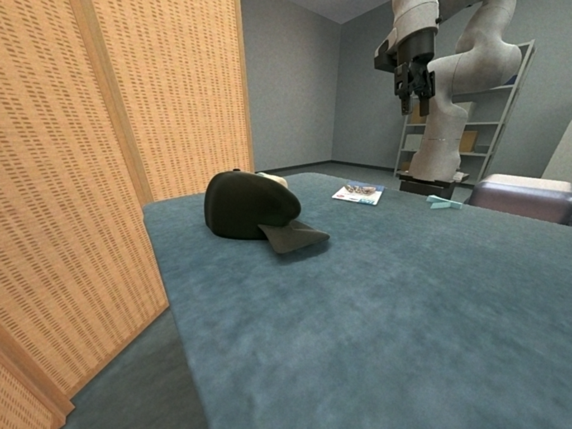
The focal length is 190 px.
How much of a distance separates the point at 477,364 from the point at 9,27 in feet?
3.637

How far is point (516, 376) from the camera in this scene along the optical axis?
0.166 m

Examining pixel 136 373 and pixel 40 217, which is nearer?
pixel 40 217

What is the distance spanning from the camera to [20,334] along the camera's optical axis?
0.564 meters

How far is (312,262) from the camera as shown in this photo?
0.311 meters

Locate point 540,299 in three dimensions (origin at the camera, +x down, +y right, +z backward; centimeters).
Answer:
(10.4, 31.2, -23.7)

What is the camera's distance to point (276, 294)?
0.825 feet

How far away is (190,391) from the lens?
74.2 centimetres

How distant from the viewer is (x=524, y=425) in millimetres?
138

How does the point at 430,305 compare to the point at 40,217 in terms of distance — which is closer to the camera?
the point at 430,305

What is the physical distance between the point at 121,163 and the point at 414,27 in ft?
3.318

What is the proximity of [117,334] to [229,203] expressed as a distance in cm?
93.2

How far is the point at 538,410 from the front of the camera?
0.477 ft

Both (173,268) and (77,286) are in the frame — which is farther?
(77,286)

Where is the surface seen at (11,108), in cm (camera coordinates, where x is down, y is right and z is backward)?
(-27.8, -71.8, -50.5)

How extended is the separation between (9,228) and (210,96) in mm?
822

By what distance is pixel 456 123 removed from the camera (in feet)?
2.061
